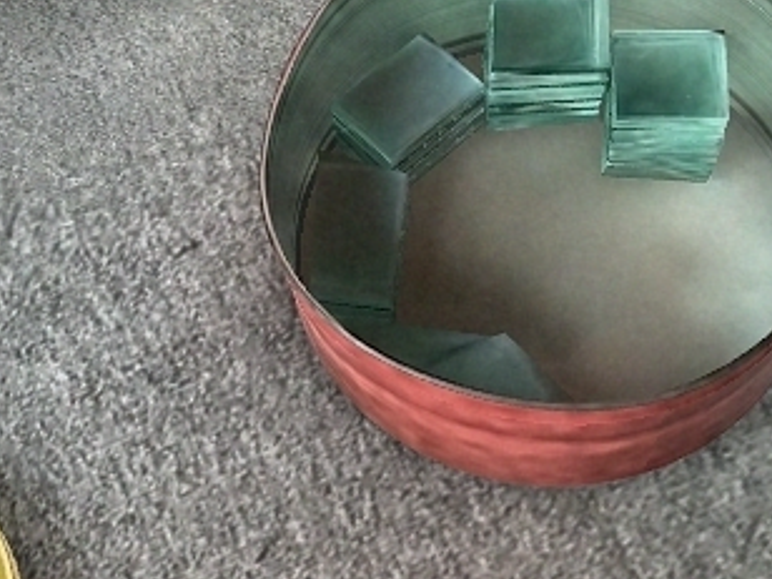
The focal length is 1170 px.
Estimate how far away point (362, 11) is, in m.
0.50
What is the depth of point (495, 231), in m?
0.51
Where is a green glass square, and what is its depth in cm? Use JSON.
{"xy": [570, 16], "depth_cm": 50.9}
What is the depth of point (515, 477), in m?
0.46
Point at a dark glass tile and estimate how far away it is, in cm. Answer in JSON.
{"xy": [432, 96], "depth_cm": 51.2}
